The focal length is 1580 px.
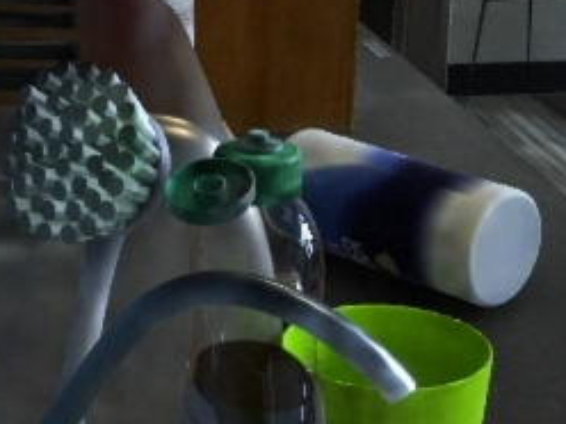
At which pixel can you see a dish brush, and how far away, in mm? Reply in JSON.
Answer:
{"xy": [99, 167], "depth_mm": 520}

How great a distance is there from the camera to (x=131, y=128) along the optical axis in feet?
1.68

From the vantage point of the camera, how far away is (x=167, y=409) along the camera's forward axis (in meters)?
0.66

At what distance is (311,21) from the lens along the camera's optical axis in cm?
131.9

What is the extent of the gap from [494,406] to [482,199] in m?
0.15

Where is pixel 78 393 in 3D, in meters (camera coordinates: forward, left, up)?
(0.409, 0.053, -0.047)

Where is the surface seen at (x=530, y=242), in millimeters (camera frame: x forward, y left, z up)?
(1003, -155, -19)

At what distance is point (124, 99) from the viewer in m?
0.52

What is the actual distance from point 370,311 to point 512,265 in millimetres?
314

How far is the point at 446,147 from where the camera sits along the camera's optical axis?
52.24 inches

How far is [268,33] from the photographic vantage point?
1.31m

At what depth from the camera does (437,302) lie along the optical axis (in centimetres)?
100.5

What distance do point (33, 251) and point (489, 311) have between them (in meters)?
0.43

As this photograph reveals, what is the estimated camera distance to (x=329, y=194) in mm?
1035
